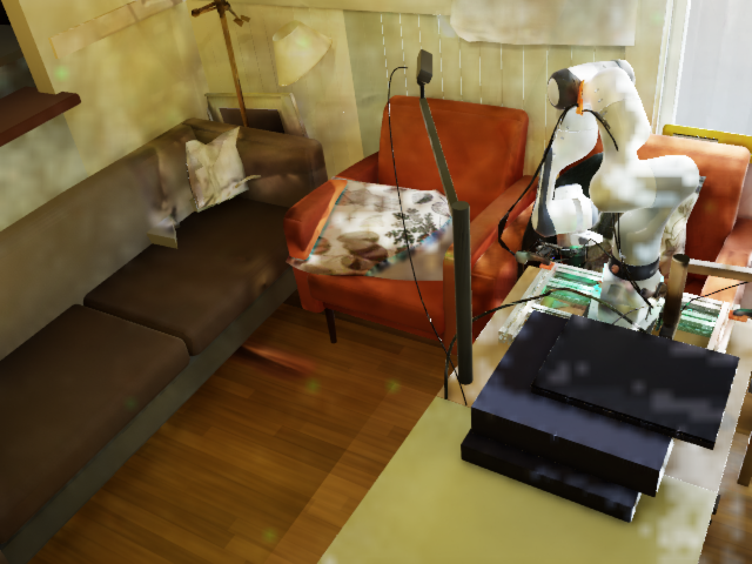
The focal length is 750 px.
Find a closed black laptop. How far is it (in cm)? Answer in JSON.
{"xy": [702, 377], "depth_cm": 152.1}
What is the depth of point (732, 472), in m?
2.403
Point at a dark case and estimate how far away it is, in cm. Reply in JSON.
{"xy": [562, 443], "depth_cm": 146.7}
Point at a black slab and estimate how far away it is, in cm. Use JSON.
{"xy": [568, 485], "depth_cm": 146.6}
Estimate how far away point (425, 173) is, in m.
2.905
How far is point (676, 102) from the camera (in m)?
2.522
